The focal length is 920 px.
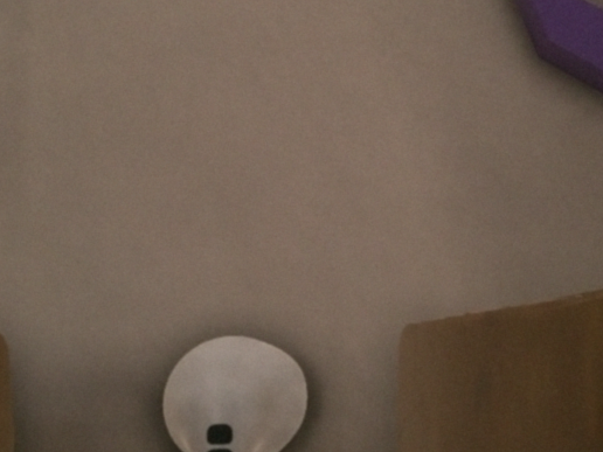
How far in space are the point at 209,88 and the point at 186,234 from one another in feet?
0.07

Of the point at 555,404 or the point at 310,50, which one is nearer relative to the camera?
the point at 555,404

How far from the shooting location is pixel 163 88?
5.08 inches

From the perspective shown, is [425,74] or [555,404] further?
[425,74]

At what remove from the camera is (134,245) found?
0.394 feet

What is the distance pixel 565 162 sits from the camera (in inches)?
5.08

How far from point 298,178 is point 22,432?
0.05 metres

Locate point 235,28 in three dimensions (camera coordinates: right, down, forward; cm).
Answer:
(-1.0, -2.9, 13.4)

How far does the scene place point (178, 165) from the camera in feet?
0.41

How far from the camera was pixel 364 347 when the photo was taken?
0.12 m

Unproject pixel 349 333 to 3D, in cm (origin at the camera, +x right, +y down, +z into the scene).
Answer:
(0.6, 1.4, 11.8)

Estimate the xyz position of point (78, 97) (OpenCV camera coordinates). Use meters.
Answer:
(-0.031, -0.018, 0.128)

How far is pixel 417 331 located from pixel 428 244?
0.04 m

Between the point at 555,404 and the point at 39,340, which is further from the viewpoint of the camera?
the point at 39,340

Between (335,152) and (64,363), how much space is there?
0.150 feet

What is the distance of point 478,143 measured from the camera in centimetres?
12.9

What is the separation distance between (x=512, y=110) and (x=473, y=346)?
0.08m

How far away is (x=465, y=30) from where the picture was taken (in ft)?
0.45

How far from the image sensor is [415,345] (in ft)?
0.28

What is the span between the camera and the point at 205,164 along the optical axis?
125 mm

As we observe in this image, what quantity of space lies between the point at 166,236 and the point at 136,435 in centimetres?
2.6
